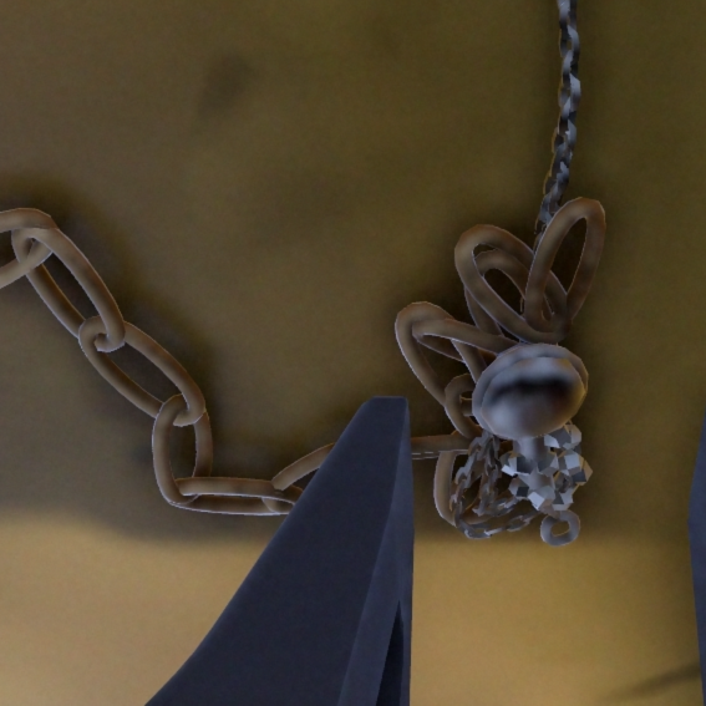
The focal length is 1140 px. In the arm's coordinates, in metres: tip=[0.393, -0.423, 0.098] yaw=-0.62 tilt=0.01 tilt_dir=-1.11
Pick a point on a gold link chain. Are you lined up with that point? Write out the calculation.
Gold link chain: pixel (519, 269)
Where the gripper would land: (551, 418)
Gap right in the picture ≈ -0.002 m
Gap up in the picture ≈ 0.012 m
Picture right, in the arm's axes = (cos(yaw), sin(yaw)) = (cos(-0.62), sin(-0.62)) = (0.814, -0.581)
Picture up, in the arm's axes = (-sin(yaw), cos(yaw)) = (0.581, 0.814)
Move = gap right · picture right + gap up · picture up = -0.002 · (0.814, -0.581) + 0.012 · (0.581, 0.814) = (0.005, 0.011) m
Target = tip + move = (0.393, -0.423) + (0.005, 0.011) = (0.398, -0.412) m
Length of the move = √(0.005² + 0.011²) = 0.012 m
Lined up (within 0.02 m)? 0.012 < 0.02, so yes
